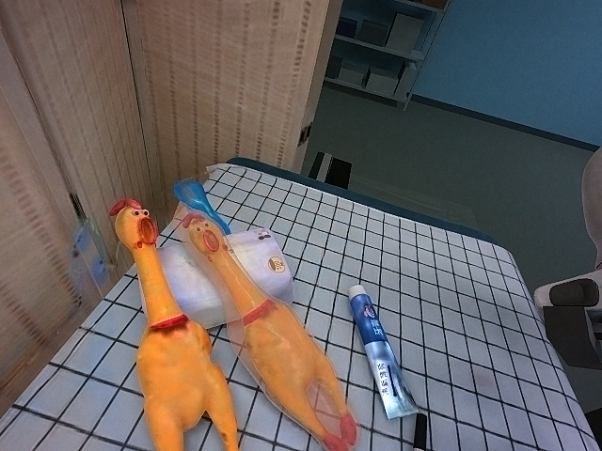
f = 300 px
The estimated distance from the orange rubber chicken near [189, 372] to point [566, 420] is 53 centimetres.
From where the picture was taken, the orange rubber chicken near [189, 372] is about 30 centimetres away.
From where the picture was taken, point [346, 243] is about 61 centimetres away.
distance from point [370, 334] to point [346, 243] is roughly 21 centimetres
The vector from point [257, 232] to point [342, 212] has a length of 27 centimetres.
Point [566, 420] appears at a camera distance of 44 centimetres.
